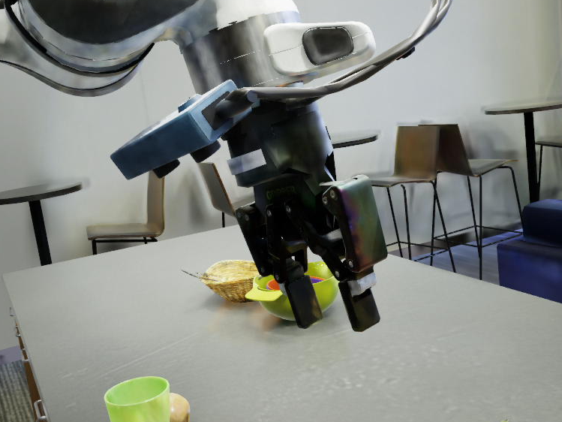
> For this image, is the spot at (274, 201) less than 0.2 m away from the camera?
no
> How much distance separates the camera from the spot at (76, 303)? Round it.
The spot at (76, 303) sits about 1.8 m away.
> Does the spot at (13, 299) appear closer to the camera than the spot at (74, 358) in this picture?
no
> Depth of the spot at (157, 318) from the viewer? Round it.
It's about 1.6 m away.
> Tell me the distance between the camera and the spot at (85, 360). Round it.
That's 1.4 m.
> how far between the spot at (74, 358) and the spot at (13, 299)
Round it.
They're about 0.6 m apart.
